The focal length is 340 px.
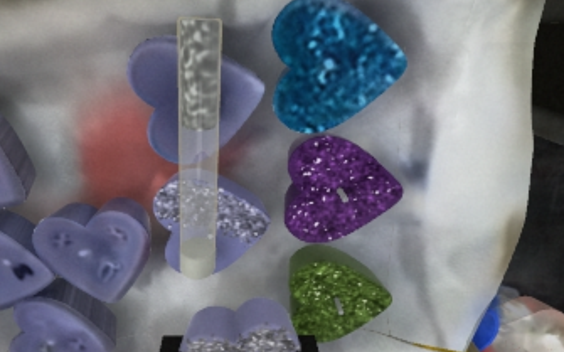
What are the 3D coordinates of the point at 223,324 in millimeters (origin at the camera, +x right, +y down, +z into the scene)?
(-19, 45, 108)

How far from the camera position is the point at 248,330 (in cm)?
10.4

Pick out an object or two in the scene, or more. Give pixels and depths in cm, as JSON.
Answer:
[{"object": "blue glitter heart candle", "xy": [342, 83], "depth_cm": 9.7}, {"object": "green glitter heart candle", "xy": [320, 272], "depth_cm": 12.5}, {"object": "silver glitter heart candle", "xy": [236, 346], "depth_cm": 10.7}, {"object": "purple glitter heart candle", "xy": [329, 206], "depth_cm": 11.4}, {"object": "decorated lilac heart", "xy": [61, 339], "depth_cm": 12.6}]

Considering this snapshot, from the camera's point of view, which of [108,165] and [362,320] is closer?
[108,165]

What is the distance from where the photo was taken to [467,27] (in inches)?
3.75

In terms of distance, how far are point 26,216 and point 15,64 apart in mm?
59

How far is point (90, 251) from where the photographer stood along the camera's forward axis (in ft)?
0.363

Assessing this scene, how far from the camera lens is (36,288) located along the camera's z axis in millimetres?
113

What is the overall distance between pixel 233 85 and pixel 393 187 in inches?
2.33

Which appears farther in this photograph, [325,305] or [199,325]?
[325,305]

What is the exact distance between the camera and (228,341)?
0.343 feet

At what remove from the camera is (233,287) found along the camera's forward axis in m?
0.140

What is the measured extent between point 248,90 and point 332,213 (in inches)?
1.93

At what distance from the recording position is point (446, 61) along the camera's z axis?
10.2 centimetres

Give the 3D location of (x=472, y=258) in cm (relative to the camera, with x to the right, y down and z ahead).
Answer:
(5.9, 2.5, 12.2)

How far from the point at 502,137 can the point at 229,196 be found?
81 millimetres

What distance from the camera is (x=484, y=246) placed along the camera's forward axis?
0.118 meters

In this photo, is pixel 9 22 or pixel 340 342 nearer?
pixel 9 22
